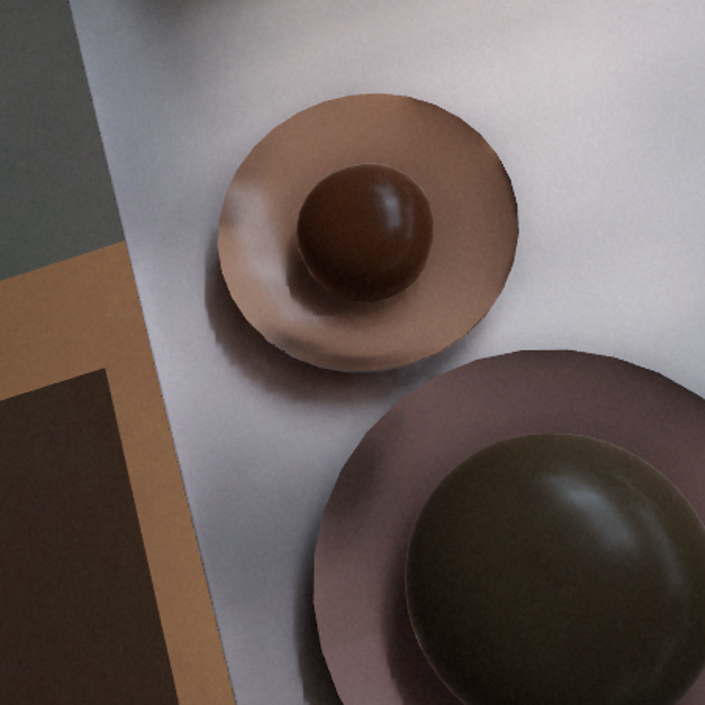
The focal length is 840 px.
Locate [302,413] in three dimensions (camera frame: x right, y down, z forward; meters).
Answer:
(-0.020, 0.025, 0.337)

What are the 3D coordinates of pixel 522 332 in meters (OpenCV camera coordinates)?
(0.068, -0.008, 0.339)

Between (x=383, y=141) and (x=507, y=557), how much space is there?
184 mm

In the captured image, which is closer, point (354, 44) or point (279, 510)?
point (279, 510)

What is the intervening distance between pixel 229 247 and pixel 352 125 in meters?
0.074

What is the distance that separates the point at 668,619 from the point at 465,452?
9.3cm

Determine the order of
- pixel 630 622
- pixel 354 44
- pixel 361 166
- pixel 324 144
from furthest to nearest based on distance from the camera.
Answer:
pixel 354 44 > pixel 324 144 > pixel 361 166 > pixel 630 622

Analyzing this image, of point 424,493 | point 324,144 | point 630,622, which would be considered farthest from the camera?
point 324,144

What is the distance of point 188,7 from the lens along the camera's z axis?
0.401 meters

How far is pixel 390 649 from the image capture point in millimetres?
296

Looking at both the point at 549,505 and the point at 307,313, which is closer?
the point at 549,505

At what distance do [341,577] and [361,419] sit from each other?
6.5 centimetres

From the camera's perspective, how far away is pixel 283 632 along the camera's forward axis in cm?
31.2

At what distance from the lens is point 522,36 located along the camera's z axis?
0.379 m

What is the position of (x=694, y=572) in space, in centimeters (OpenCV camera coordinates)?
(10.6, 6.9, 26.2)

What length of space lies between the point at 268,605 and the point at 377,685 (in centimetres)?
5.2

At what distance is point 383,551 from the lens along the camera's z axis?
0.307 metres

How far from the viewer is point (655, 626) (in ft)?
0.832

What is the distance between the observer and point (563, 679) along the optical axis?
0.252 metres

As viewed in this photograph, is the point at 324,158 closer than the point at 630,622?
No

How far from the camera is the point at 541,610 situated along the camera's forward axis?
0.836ft

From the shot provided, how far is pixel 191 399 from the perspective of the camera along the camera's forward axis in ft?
1.124

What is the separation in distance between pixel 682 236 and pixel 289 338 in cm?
16.2
